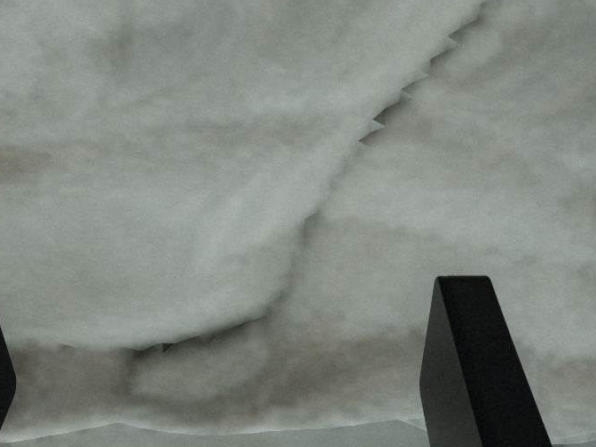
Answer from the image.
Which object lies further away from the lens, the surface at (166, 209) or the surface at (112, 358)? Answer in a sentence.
Between the surface at (166, 209) and the surface at (112, 358), the one lying at greater depth is the surface at (112, 358).
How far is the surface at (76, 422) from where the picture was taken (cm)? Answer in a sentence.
In this image, the depth of the surface at (76, 422) is roughly 15.0 centimetres.
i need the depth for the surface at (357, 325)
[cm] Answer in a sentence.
Measured from the camera, the surface at (357, 325) is 14.7 centimetres away.
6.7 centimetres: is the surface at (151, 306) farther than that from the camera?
yes
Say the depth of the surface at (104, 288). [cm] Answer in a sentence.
The image puts the surface at (104, 288) at a depth of 14.1 centimetres.
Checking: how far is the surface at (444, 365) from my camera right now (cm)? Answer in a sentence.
The surface at (444, 365) appears at a camera distance of 8.5 centimetres.
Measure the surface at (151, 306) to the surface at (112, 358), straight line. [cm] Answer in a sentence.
The estimated distance from the surface at (112, 358) to the surface at (151, 306) is 1.9 centimetres.
